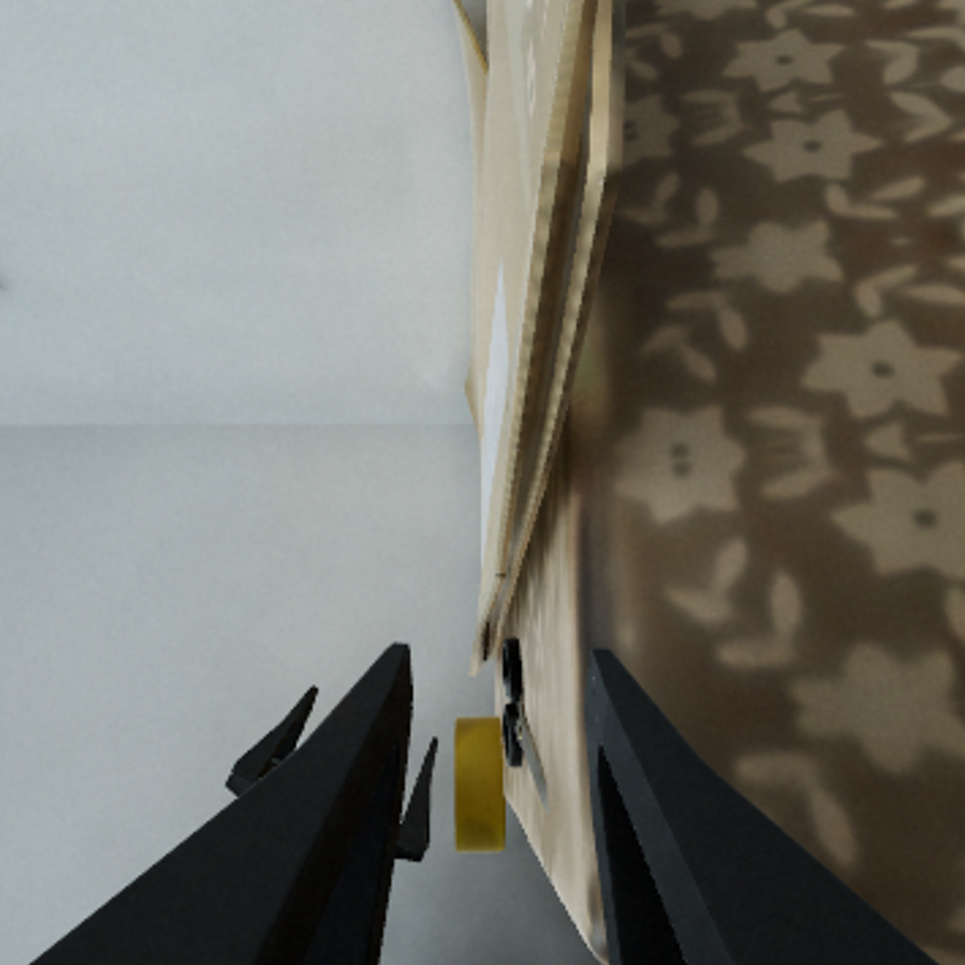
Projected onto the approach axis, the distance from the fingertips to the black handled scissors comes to 15.4 cm.
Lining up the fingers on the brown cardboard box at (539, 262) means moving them 0.4 cm to the right and 6.3 cm up.
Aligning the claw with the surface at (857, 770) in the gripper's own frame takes 8.2 cm to the right and 4.7 cm down.
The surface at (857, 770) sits 14.6 cm from the camera.
